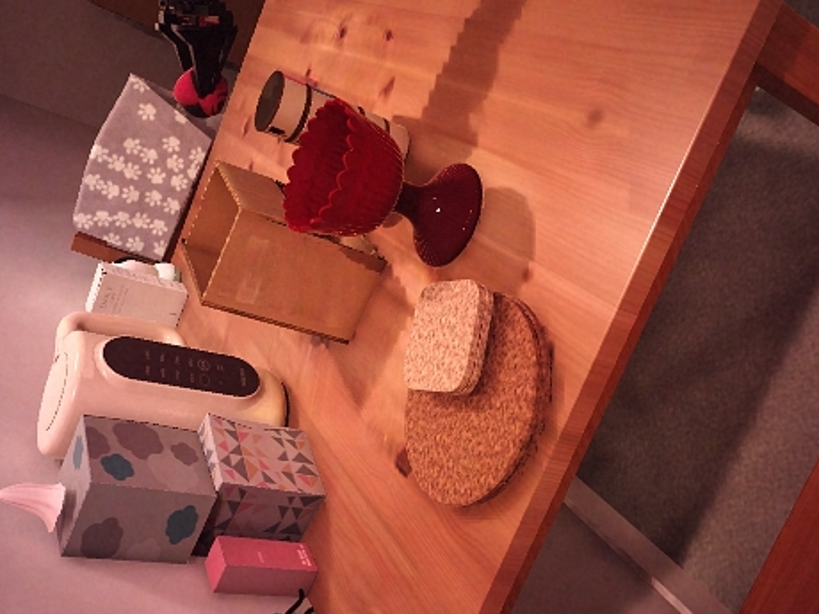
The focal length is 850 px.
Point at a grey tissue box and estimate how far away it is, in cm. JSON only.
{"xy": [146, 518], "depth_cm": 84.4}
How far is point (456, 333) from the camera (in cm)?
73.3
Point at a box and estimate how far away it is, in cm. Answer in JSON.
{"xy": [243, 203], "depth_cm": 86.9}
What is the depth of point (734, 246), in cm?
152.5
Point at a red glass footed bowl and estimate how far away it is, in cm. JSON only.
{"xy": [332, 178], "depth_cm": 85.4}
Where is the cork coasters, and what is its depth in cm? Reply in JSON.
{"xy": [467, 310], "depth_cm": 72.9}
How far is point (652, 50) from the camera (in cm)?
69.0
